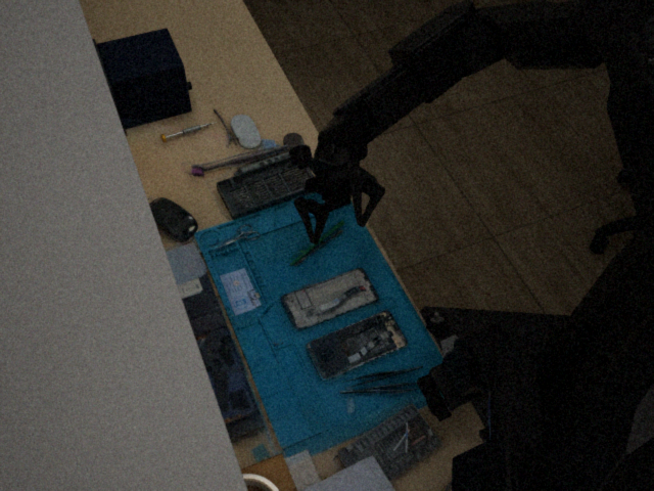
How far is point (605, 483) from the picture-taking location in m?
0.57

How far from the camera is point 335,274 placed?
1.15 m

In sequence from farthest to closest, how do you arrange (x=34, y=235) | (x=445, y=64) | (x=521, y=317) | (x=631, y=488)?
(x=521, y=317)
(x=445, y=64)
(x=631, y=488)
(x=34, y=235)

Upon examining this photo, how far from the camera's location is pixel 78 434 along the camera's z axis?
439 millimetres

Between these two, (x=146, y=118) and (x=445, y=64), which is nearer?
(x=445, y=64)

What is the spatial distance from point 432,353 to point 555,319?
0.77 m

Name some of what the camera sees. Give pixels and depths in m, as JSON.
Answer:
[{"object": "disassembled phone", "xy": [387, 340], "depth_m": 1.073}, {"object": "blue work mat", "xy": [302, 433], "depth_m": 0.976}]

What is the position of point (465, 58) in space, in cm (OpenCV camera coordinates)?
(24.5, -33.0, 113.2)

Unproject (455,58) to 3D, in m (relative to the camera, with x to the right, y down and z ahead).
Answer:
(0.224, -0.325, 1.116)

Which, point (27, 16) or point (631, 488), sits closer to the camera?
point (631, 488)

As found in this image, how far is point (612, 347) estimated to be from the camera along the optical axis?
105.3 cm

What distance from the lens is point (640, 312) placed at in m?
0.97

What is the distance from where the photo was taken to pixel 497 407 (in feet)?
2.42

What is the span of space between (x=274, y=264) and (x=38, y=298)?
0.67 m

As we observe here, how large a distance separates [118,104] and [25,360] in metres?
0.90

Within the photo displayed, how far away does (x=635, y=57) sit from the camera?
65.5 centimetres

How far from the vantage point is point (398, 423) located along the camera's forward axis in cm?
99.3

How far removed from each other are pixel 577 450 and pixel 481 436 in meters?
0.16
